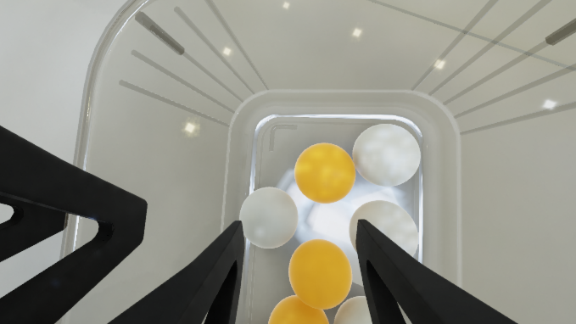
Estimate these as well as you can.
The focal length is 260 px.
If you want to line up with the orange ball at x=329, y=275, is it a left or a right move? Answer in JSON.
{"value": "right"}
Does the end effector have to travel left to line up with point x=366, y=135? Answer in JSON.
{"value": false}
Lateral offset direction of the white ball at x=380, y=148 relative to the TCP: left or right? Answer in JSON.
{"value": "right"}
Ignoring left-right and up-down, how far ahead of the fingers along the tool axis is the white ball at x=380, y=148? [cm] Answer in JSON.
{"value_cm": 5.6}
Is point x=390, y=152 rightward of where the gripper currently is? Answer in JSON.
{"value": true}
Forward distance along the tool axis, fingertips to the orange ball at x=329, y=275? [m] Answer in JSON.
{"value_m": 0.023}
